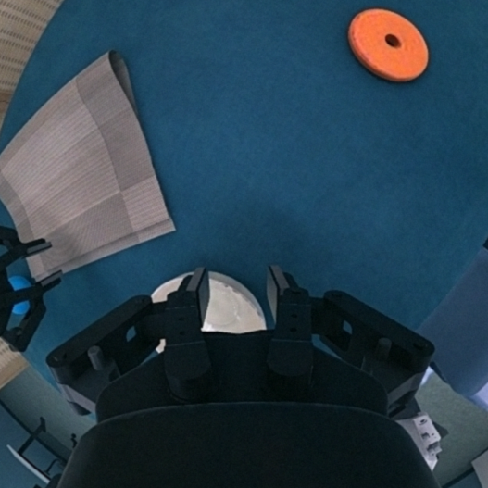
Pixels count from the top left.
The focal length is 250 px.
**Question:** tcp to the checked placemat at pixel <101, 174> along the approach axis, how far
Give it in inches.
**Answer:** 5.0 in.

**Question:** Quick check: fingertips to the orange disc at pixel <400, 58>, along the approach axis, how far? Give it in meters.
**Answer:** 0.058 m.

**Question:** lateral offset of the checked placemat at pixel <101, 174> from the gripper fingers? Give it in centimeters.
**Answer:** Left 15.7 cm.

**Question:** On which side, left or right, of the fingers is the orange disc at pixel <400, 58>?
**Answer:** Right.

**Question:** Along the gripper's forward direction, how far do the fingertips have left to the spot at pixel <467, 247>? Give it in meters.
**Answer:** 0.054 m.

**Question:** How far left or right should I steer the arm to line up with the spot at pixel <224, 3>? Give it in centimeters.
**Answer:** Left 1.6 cm.

